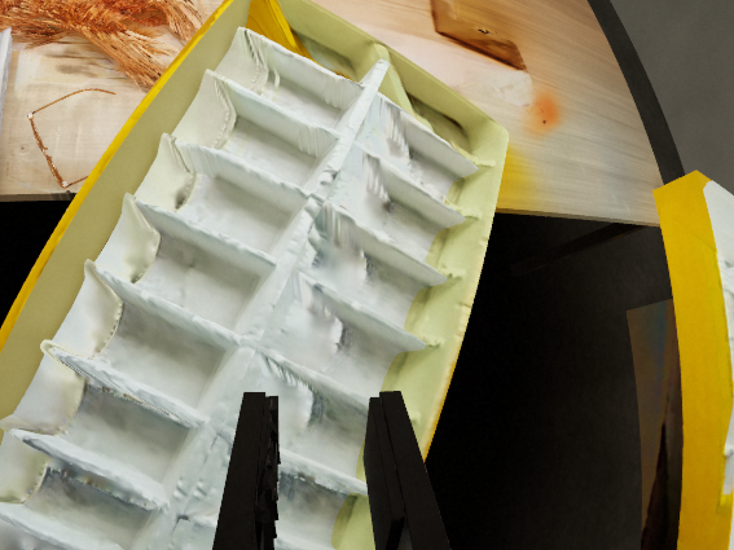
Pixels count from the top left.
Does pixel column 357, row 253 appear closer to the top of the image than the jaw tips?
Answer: yes
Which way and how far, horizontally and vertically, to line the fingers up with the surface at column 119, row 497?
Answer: left 6.7 inches / down 9.4 inches
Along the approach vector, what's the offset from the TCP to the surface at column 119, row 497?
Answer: 6.0 inches
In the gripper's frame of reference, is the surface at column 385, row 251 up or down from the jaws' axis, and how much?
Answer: down 3.1 inches
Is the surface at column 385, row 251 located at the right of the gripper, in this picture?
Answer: yes
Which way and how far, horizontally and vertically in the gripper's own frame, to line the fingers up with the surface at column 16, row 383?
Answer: left 10.0 inches / down 5.2 inches
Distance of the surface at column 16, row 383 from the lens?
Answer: 13.9 inches
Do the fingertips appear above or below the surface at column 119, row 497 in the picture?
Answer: above
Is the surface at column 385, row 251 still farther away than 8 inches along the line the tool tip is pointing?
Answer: yes
